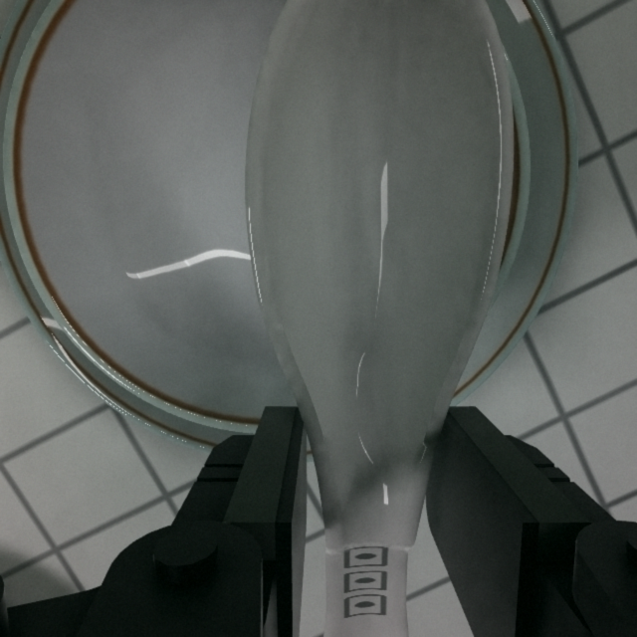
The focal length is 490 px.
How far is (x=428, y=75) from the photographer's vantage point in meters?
0.066

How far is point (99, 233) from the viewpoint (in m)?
0.137

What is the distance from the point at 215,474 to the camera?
6.5 cm

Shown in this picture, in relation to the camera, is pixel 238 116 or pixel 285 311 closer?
pixel 285 311

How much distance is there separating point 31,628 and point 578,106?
185 millimetres

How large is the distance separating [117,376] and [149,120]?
73 millimetres

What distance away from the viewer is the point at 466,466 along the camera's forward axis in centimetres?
6.4

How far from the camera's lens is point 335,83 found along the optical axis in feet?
0.223

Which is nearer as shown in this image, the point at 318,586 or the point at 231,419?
the point at 231,419

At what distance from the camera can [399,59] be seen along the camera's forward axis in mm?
66

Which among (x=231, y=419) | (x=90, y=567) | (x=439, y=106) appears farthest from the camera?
(x=90, y=567)

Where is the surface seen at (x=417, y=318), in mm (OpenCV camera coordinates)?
(16, 0, 80)

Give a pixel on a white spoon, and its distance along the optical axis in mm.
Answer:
[398, 223], 80 mm

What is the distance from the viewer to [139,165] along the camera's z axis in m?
0.141

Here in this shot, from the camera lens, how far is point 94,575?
7.27 inches

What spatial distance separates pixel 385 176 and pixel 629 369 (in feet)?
0.468

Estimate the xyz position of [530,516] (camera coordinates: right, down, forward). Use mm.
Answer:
(21, 19, 48)

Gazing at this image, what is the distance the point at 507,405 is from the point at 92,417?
0.148 meters
